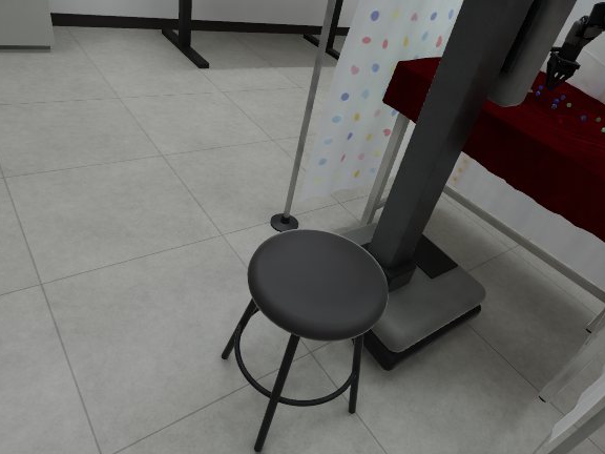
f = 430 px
### Please estimate how far point x=413, y=84 lies from the stool at x=319, y=279.
Best guess: 0.77 m.

### Work out whether point x=413, y=84 or point x=176, y=121 is the more distant one.
Point x=176, y=121 is more distant.

### distance camera the stool at x=319, y=279
Somewhere near 0.94 m.

